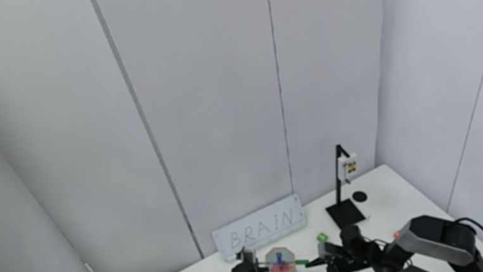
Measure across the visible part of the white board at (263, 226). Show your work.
Actual span ~ 35.2 cm
Opposite edges: (217, 249), (302, 209)
Span in pixels = sqrt((302 - 217)**2 + (249 - 209)**2) = 94 px
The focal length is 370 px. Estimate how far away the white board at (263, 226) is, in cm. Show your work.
Depth = focal length * actual span / span in pixels = 370 * 35.2 / 94 = 138.6 cm
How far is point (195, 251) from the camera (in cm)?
136.9
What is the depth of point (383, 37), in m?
1.327
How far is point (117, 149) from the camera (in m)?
1.051
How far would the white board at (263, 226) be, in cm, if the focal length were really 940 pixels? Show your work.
Depth = focal length * actual span / span in pixels = 940 * 35.2 / 94 = 352.0 cm
